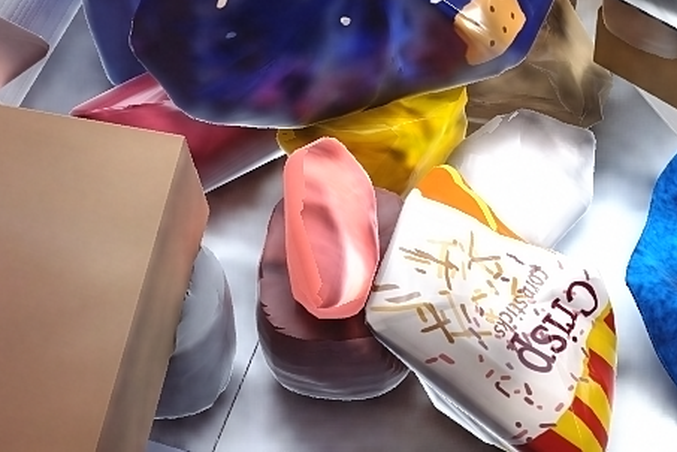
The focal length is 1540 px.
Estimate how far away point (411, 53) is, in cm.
80.9
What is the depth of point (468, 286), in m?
0.75
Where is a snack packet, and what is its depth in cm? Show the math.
Position in the image: (484, 288)
Edge pixels: (387, 249), (613, 404)
Size in pixels = √((613 - 387)² + (404 - 249)²) = 274 px
Real size ≈ 13.7 cm
Depth = focal length · real size / size in pixels = 1540 · 13.7 / 274 = 77.0 cm
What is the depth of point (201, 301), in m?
0.74
